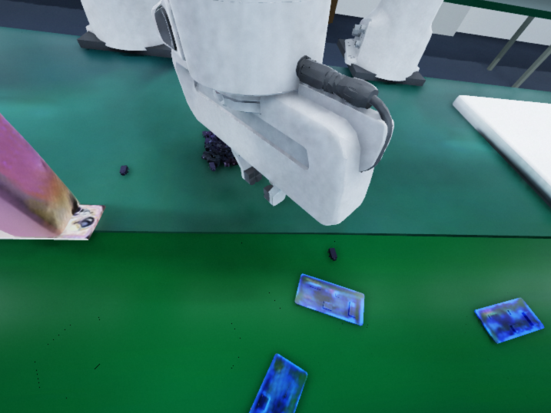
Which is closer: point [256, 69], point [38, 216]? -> point [256, 69]
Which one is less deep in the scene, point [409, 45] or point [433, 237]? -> point [433, 237]
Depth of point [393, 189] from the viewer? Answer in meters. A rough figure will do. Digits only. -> 0.30
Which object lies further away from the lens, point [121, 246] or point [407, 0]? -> point [407, 0]
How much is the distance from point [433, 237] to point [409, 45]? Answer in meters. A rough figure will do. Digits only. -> 0.42
